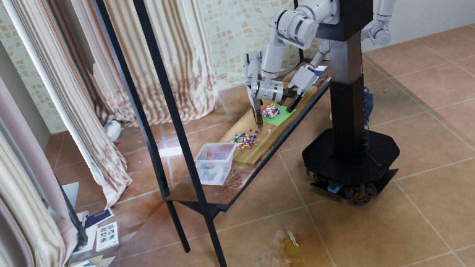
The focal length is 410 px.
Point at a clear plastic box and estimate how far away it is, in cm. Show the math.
Position in the image: (218, 170)
Edges: (215, 142), (215, 184)
Apparent size = 184 − 142 = 42 px
True size ≈ 23.4 cm
Distance = focal length × true size ÷ apparent size = 410 × 23.4 ÷ 42 = 228.4 cm
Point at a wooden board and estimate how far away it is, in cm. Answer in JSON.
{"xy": [264, 144], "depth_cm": 242.2}
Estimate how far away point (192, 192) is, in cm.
221.6
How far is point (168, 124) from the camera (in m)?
3.75
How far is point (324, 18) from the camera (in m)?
1.87
